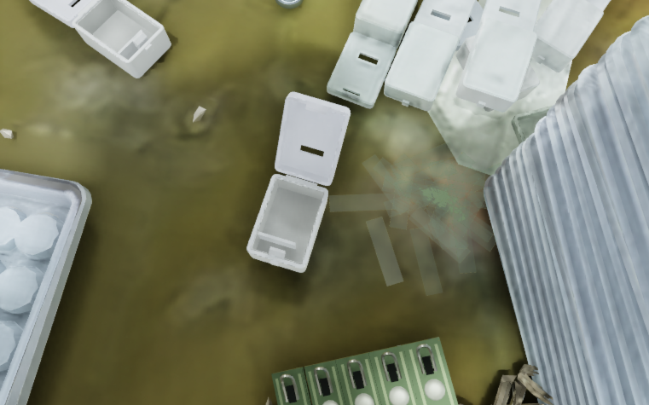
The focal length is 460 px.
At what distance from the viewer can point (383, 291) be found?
147 millimetres

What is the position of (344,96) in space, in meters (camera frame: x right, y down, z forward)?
(0.007, -0.038, 0.163)

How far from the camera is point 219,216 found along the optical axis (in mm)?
151

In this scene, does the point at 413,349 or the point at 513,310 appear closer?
the point at 413,349

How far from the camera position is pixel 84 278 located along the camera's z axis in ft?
0.473

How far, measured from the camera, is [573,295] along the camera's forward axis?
10.9 centimetres

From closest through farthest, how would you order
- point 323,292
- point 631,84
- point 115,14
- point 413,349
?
point 631,84 < point 413,349 < point 323,292 < point 115,14

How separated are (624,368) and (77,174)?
162 millimetres

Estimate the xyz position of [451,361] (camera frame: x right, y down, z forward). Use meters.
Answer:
(0.039, 0.049, 0.141)

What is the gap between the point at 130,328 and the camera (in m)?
0.140

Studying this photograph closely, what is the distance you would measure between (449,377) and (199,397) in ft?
0.237

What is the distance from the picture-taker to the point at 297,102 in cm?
13.2

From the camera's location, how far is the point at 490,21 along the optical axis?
150mm

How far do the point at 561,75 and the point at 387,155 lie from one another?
0.074 m

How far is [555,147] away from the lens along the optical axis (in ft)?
0.360

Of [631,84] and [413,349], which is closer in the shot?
[631,84]

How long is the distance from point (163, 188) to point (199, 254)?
0.026 metres
